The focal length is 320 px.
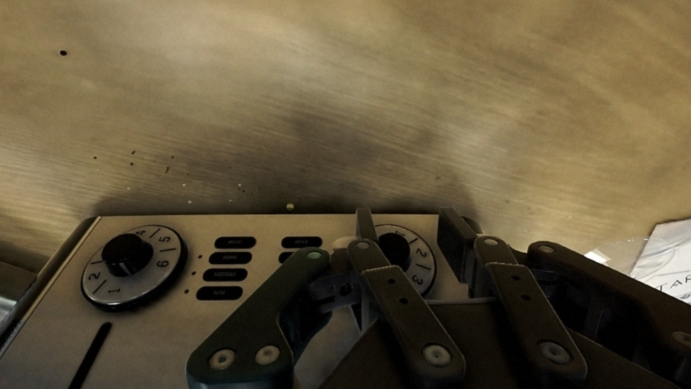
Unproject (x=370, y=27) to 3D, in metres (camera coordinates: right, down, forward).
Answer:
(0.011, -0.071, 0.132)

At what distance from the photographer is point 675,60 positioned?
0.140 meters

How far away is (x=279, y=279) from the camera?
0.337 feet

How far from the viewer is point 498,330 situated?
0.084 m

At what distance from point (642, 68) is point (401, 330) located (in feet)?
0.555

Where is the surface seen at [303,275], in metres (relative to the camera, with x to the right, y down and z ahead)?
(-0.013, 0.026, 0.105)

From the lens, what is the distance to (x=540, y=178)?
196mm

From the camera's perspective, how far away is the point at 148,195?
21.3 centimetres

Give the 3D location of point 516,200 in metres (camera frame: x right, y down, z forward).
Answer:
(0.115, 0.003, 0.212)

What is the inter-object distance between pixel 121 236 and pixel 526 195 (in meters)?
0.241

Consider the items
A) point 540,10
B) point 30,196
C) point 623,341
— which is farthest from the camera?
point 30,196

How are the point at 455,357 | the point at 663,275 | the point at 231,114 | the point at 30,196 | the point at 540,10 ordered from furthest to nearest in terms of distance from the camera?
the point at 663,275 > the point at 30,196 > the point at 231,114 > the point at 540,10 > the point at 455,357

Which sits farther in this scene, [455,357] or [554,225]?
[554,225]

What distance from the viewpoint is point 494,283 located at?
95 millimetres

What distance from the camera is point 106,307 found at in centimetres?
16.4

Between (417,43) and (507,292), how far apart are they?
10.6 cm

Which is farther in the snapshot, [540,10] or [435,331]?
[540,10]

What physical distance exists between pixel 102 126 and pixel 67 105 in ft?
0.054

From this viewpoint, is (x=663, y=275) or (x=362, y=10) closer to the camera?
(x=362, y=10)

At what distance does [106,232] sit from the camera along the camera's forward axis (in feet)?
0.665

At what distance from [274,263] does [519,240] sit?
0.186 m

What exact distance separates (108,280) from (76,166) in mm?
75

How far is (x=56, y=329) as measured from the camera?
0.533 ft
